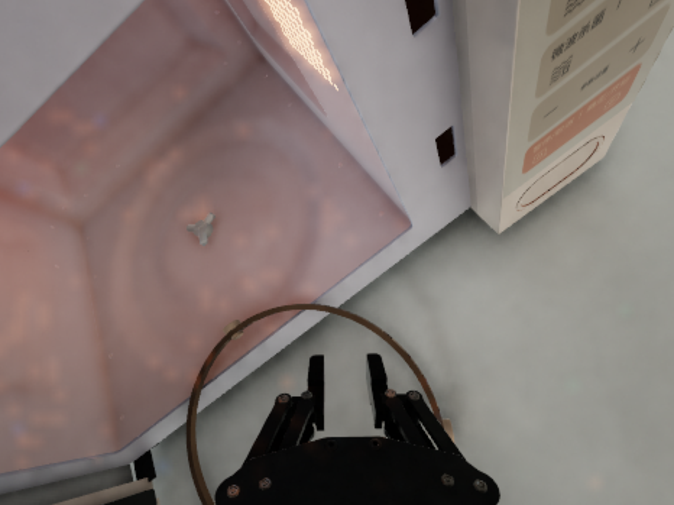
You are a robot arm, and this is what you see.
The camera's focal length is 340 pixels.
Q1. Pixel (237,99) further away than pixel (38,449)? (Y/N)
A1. Y.

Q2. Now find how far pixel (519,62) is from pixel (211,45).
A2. 319 millimeters.

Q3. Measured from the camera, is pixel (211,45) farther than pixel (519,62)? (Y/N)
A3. Y.

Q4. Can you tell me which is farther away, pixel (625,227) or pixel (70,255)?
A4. Pixel (70,255).

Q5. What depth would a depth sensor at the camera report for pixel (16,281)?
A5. 289 millimeters.

